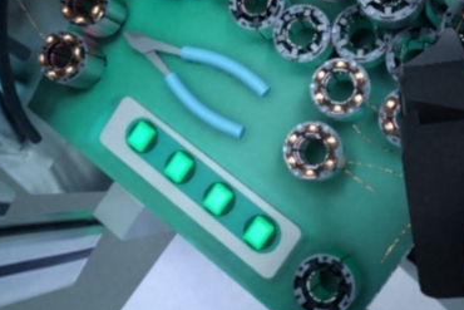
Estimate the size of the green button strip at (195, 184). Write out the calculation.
Actual size ≈ 16.0 cm
Opposite edges: (110, 119), (288, 256)
Size in pixels = √((288 − 110)² + (256 − 119)²) = 225 px
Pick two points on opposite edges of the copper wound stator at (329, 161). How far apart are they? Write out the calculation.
Actual size ≈ 3.0 cm
Opposite edges: (327, 179), (335, 130)
Size in pixels = √((335 − 327)² + (179 − 130)²) = 50 px
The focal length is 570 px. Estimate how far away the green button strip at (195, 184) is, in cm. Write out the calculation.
Distance from the camera = focal length × actual size / size in pixels = 570 × 16.0 / 225 = 40.5 cm
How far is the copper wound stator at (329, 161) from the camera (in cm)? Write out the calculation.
Distance from the camera = focal length × actual size / size in pixels = 570 × 3.0 / 50 = 34.2 cm
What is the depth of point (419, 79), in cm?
16.1
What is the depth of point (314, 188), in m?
0.380
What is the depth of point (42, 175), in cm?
44.2
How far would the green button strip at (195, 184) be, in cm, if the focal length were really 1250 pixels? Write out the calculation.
Distance from the camera = focal length × actual size / size in pixels = 1250 × 16.0 / 225 = 88.9 cm
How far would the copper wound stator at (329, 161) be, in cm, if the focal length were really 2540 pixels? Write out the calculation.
Distance from the camera = focal length × actual size / size in pixels = 2540 × 3.0 / 50 = 152.4 cm
